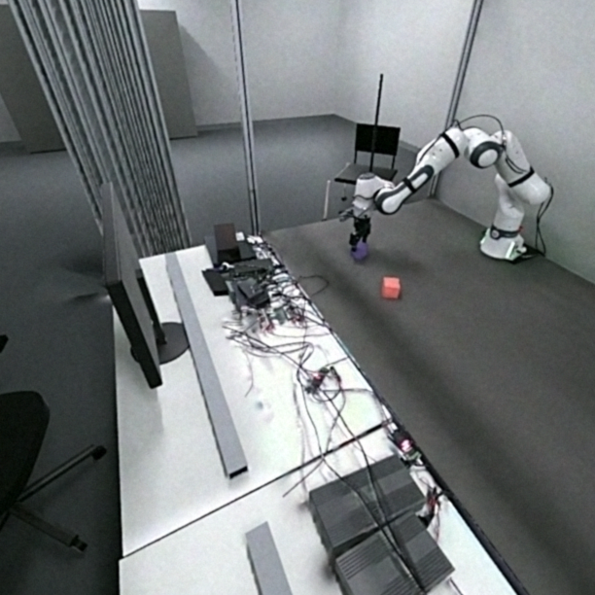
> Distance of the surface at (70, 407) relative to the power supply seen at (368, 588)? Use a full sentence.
Between the power supply seen at (368, 588) and the surface at (70, 407), the distance is 181.1 cm.
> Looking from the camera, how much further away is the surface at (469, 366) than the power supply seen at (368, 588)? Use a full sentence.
Behind the power supply seen at (368, 588), at a greater camera distance, sits the surface at (469, 366), by 44.1 cm.
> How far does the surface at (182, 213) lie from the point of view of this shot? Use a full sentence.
The distance between the lens and the surface at (182, 213) is 272.7 cm.
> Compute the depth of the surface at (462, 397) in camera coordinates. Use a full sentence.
The surface at (462, 397) appears at a camera distance of 102.4 cm.
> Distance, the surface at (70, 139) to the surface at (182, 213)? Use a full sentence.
A string stretched from the surface at (70, 139) to the surface at (182, 213) would measure 82.7 cm.
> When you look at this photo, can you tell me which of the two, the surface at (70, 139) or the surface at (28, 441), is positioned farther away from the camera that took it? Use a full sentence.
In this photo, of the surface at (70, 139) and the surface at (28, 441), the more distant one is the surface at (70, 139).
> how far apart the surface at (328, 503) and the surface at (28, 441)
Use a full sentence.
The surface at (28, 441) lies at a distance from the surface at (328, 503) of about 109.1 cm.
